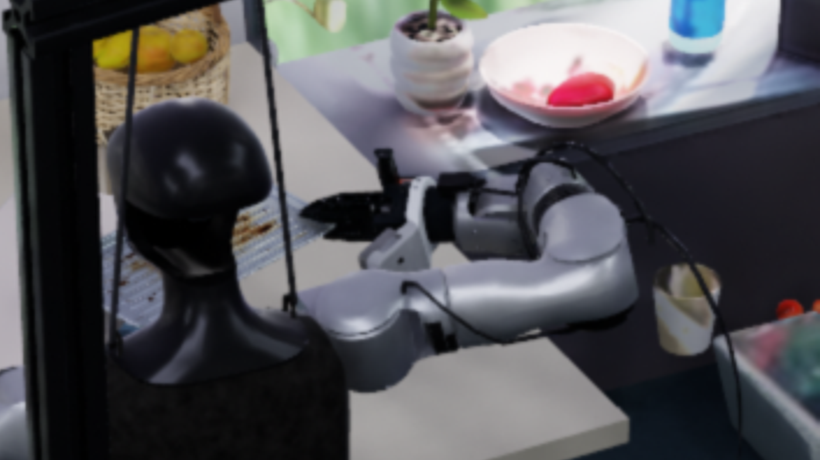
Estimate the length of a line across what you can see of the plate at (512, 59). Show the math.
Actual span ≈ 18.6 cm
Edges: (483, 75), (650, 75)
Span in the image = 650 − 483 = 167 px
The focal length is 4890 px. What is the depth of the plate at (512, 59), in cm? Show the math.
Distance from the camera = focal length × actual span / span in the image = 4890 × 18.6 / 167 = 544.6 cm
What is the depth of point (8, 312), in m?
4.081
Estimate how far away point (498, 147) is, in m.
5.441
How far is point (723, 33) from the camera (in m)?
5.629
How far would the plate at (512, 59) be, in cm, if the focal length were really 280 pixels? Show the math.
Distance from the camera = focal length × actual span / span in the image = 280 × 18.6 / 167 = 31.2 cm
